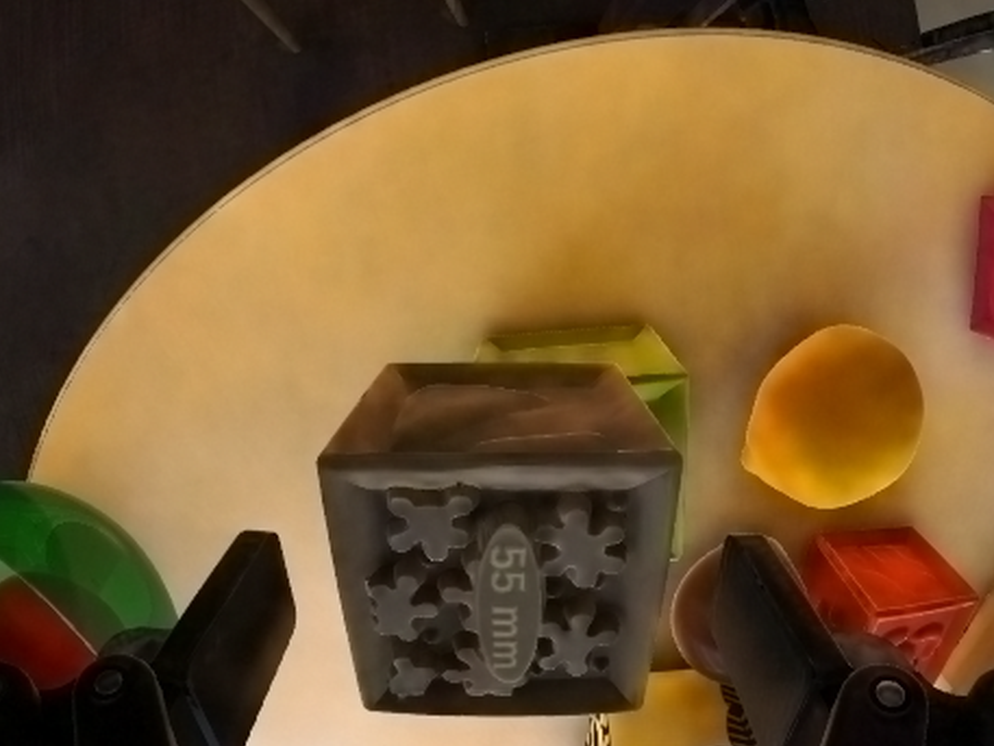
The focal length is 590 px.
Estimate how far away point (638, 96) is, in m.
0.162
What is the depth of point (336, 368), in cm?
19.1
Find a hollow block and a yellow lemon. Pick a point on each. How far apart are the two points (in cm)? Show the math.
Hollow block: pixel (486, 605), depth ≈ 9.2 cm
Yellow lemon: pixel (840, 377), depth ≈ 14.8 cm
Offset across the image ≈ 10.6 cm
Depth offset = 14.8 - 9.2 = 5.6 cm
Straight-line distance = √(offset across the image² + depth offset²) = √(10.6² + 5.6²) = 12.0 cm
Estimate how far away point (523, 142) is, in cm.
16.7
